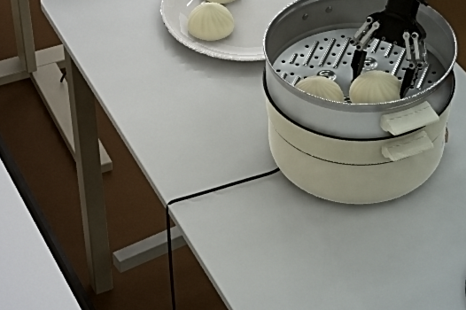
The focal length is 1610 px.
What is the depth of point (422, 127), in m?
2.44
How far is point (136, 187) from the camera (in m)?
3.67
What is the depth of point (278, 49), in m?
2.59
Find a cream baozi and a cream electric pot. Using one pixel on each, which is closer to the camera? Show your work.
Cream baozi: pixel (213, 28), depth ≈ 283.1 cm
Cream electric pot: pixel (383, 174), depth ≈ 247.6 cm
Compare the depths: 247.6 < 283.1
Answer: cream electric pot
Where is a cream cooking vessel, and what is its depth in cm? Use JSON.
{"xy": [357, 148], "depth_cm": 243.1}
